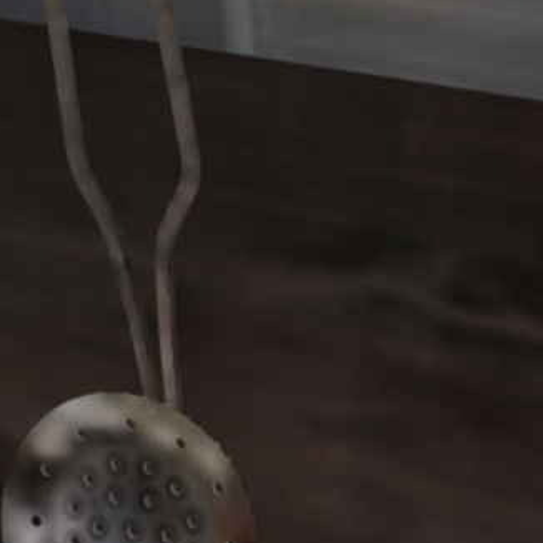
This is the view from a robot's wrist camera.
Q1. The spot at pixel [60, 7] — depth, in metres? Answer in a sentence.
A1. It's roughly 0.167 metres from the lens.

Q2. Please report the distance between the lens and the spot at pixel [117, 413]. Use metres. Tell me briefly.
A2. Roughly 0.202 metres.

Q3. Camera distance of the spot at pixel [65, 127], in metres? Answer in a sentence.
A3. The camera is 0.176 metres from the spot at pixel [65, 127].

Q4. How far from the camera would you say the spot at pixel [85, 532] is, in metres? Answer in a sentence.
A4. It's about 0.208 metres away.

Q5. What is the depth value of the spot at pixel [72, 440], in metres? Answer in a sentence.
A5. That's 0.207 metres.

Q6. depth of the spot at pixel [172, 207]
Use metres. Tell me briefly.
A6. 0.176 metres from the camera.

